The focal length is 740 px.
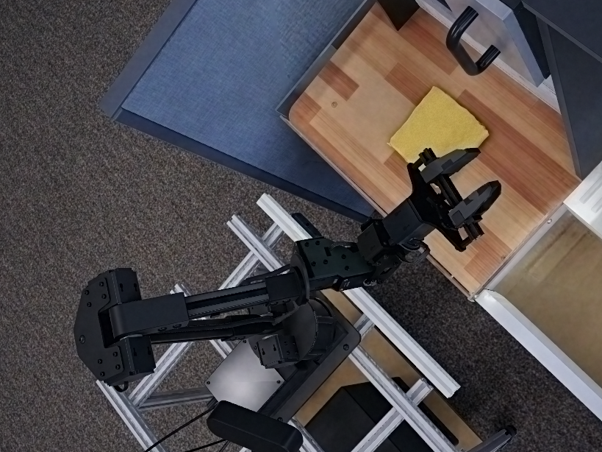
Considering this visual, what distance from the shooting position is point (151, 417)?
177.1cm

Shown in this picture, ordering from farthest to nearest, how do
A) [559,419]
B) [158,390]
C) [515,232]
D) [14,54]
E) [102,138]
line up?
1. [14,54]
2. [102,138]
3. [158,390]
4. [559,419]
5. [515,232]

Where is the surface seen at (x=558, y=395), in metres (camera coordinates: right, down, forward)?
(0.484, 0.319, 1.374)

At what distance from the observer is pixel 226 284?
1.137 meters

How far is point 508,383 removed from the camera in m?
1.417

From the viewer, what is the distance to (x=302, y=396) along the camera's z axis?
1027 mm

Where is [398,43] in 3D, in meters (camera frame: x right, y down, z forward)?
(0.137, -0.257, 1.038)

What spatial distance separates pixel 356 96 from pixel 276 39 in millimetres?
138

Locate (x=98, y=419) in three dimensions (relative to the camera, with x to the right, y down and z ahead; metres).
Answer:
(-0.499, 0.479, 1.839)

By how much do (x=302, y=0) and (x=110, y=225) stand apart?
1.059m

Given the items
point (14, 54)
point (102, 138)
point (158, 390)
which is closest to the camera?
point (158, 390)

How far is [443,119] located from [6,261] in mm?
1474

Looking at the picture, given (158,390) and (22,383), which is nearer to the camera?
(158,390)

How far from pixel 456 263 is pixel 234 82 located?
0.392m

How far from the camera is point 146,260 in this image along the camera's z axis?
72.31 inches

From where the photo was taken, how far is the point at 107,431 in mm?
1823

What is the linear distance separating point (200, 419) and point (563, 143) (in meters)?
1.116

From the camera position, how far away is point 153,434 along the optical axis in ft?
3.780

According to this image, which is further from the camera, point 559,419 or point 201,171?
point 201,171

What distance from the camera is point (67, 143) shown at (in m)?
2.000

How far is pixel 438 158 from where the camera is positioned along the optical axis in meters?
0.673

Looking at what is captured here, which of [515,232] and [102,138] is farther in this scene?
[102,138]

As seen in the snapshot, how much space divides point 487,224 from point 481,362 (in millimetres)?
576
